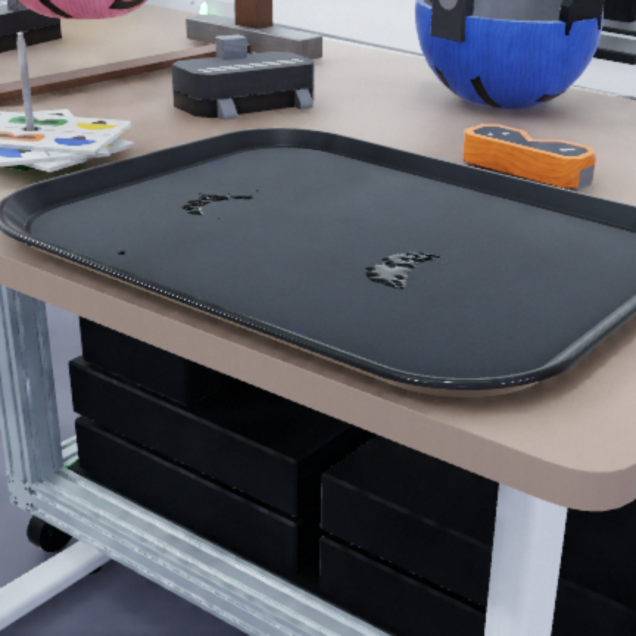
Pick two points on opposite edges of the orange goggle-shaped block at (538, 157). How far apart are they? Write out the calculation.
Physical size ~ 9.4 cm
Edge pixels: (464, 139), (594, 171)
Size in pixels = sqrt((594 - 464)**2 + (171 - 139)**2) = 134 px
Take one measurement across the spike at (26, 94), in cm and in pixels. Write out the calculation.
Physical size ~ 6.2 cm
Edge pixels: (19, 32), (30, 130)
Size in pixels = sqrt((30 - 19)**2 + (130 - 32)**2) = 99 px
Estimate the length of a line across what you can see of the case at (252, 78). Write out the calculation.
Physical size ~ 11.2 cm
Edge pixels: (172, 78), (314, 78)
Size in pixels = 314 - 172 = 142 px
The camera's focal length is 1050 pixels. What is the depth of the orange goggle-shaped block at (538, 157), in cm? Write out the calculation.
Depth = focal length * physical size / size in pixels = 1050 * 9.4 / 134 = 73.7 cm
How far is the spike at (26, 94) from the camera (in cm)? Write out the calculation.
Depth = focal length * physical size / size in pixels = 1050 * 6.2 / 99 = 65.8 cm
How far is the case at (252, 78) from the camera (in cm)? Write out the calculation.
Depth = focal length * physical size / size in pixels = 1050 * 11.2 / 142 = 82.8 cm
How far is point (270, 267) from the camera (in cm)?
54.4
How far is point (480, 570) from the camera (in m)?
1.237
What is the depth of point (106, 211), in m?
0.602
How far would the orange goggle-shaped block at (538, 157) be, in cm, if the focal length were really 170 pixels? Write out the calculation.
Depth = focal length * physical size / size in pixels = 170 * 9.4 / 134 = 11.9 cm
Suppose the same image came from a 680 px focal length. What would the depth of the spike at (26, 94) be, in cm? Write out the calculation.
Depth = focal length * physical size / size in pixels = 680 * 6.2 / 99 = 42.6 cm
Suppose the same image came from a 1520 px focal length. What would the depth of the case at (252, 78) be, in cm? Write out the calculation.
Depth = focal length * physical size / size in pixels = 1520 * 11.2 / 142 = 119.9 cm
